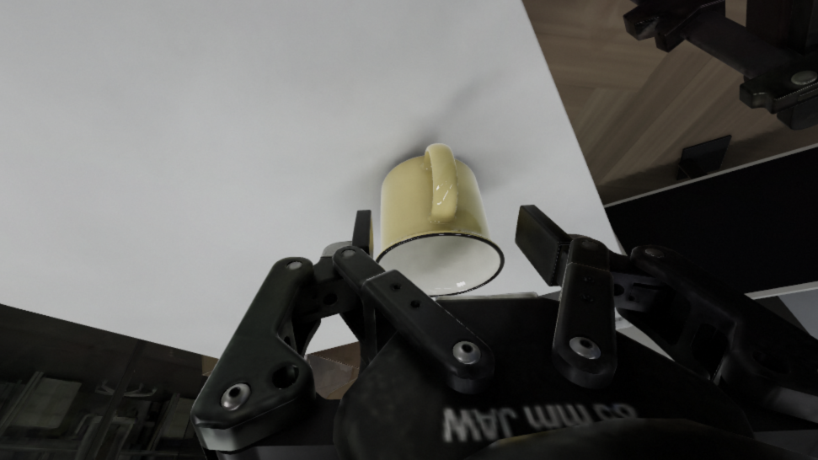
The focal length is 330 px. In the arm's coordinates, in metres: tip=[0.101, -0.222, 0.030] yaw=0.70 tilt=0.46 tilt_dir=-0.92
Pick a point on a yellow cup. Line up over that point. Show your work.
Yellow cup: pixel (447, 253)
Spot straight below the gripper: (425, 106)
Gap right in the picture: about 0.024 m
Gap up in the picture: about -0.121 m
Picture right, in the arm's axes = (cos(yaw), sin(yaw)) = (cos(0.70), sin(0.70)) = (0.765, 0.644)
Picture up, in the arm's axes = (-sin(yaw), cos(yaw)) = (-0.644, 0.765)
Move = gap right * picture right + gap up * picture up = 0.024 * (0.765, 0.644) + (-0.121) * (-0.644, 0.765) = (0.096, -0.077) m
New position = tip + move = (0.101, -0.222) + (0.096, -0.077) = (0.197, -0.299) m
Length of the move = sqrt(0.096^2 + (-0.077)^2) = 0.123 m
Lined up to begin with (within 0.02 m)? 0.123 >= 0.02, so no
